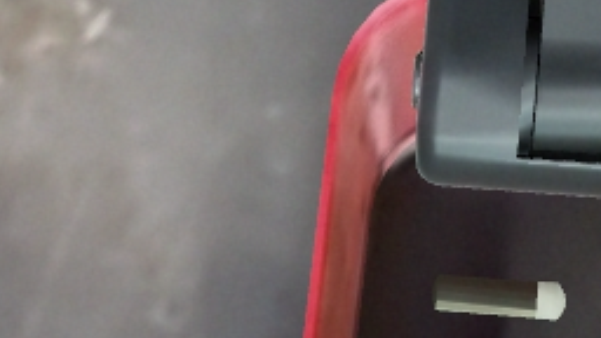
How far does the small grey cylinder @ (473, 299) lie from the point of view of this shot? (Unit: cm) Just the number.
33.7
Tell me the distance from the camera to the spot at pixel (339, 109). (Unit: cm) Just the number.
30.6
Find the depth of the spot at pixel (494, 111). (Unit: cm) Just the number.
11.6
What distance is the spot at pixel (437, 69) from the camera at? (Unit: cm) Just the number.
11.7
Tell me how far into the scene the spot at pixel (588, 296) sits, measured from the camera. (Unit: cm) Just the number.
33.7
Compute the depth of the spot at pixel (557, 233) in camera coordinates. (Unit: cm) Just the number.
34.4
